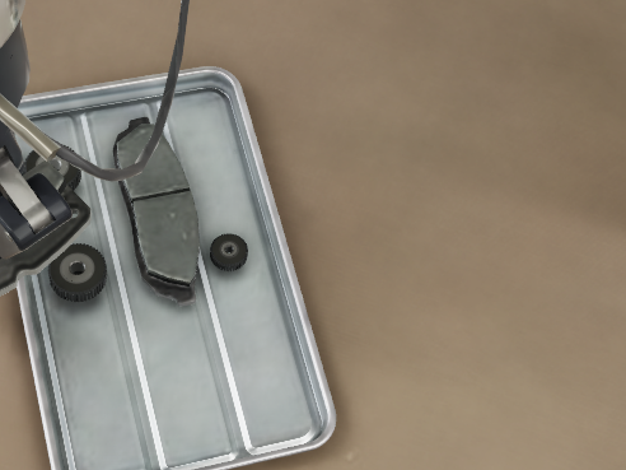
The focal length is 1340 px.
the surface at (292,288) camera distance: 72 centimeters
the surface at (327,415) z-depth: 69 centimeters
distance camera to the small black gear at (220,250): 73 centimeters
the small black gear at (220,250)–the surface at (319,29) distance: 17 centimeters
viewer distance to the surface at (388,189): 78 centimeters
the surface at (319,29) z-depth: 83 centimeters
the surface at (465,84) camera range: 82 centimeters
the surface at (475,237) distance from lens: 77 centimeters
